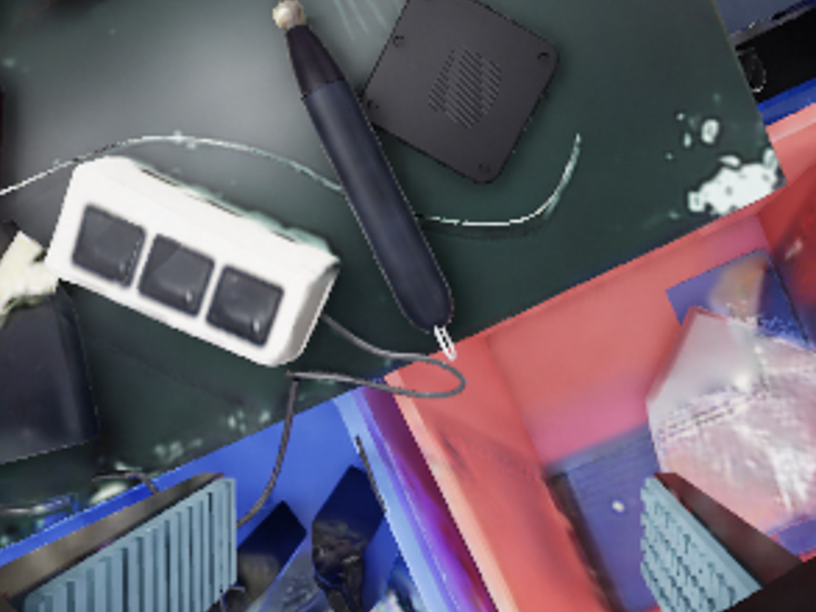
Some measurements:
[INFO] Euclidean distance the bubble wrap bag seen at 739,413 to the dark soldering iron seen at 402,237 (millimeters): 543
[INFO] the white power strip seen at 243,301 maximum length (millimeters): 173
[INFO] gripper opening for the white power strip seen at 243,301 (millimeters): 86
[INFO] the bubble wrap bag seen at 739,413-the dark soldering iron seen at 402,237 closer to camera: dark soldering iron
